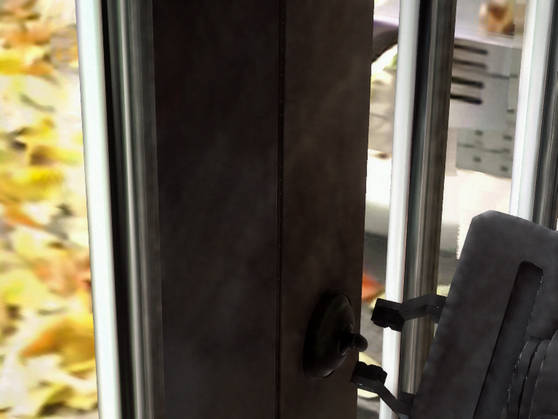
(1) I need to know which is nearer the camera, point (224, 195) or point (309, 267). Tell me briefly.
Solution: Point (224, 195), it seems.
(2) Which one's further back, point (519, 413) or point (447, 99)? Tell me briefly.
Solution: Point (447, 99) is further.
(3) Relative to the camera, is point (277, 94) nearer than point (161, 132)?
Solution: No
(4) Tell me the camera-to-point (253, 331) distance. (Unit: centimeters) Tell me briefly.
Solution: Looks like 83.7cm.
